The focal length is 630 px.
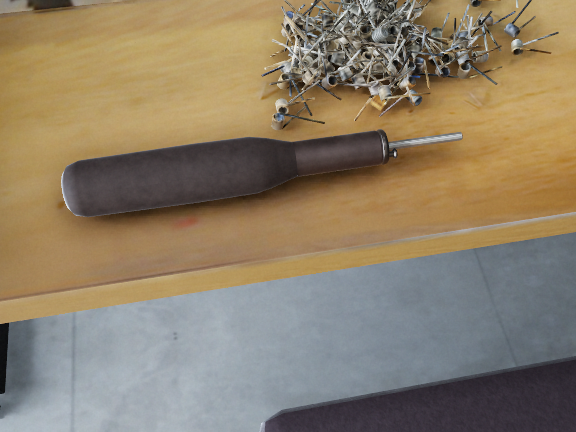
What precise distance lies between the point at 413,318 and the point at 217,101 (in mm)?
739

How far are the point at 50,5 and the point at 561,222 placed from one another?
0.201 metres

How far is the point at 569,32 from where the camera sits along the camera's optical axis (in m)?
0.238

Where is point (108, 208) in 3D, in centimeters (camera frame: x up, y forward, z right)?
(0.2, 18.7, -5.3)

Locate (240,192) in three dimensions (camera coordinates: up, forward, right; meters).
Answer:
(0.007, 0.191, -0.014)

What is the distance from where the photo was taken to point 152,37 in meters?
0.237

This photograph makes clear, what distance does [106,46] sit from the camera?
235 mm

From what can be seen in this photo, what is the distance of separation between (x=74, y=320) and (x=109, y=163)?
0.785 meters

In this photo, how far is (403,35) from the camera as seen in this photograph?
0.221 m

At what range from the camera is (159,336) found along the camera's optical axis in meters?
0.896

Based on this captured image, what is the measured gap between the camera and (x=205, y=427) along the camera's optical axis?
831 millimetres

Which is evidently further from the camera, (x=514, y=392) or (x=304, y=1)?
(x=514, y=392)

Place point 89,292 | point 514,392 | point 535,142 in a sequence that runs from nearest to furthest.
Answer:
point 89,292
point 535,142
point 514,392

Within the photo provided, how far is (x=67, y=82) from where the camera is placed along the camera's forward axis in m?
0.226

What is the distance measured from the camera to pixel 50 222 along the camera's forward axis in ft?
0.643

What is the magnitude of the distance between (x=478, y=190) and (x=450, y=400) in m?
0.190

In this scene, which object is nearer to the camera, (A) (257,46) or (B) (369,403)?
(A) (257,46)
